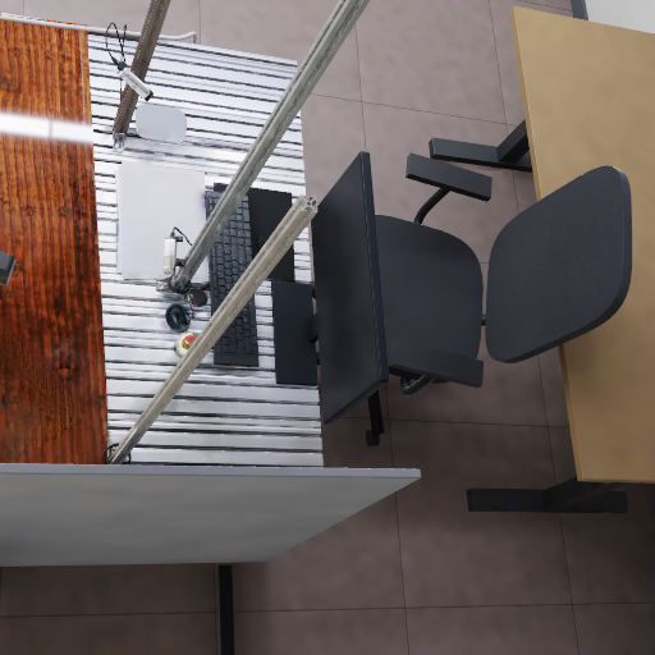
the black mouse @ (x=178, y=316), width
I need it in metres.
approx. 0.06m
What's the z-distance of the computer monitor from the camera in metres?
approx. 2.52m
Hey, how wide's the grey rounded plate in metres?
approx. 0.13m
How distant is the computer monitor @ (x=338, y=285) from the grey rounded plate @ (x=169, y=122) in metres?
approx. 0.67m
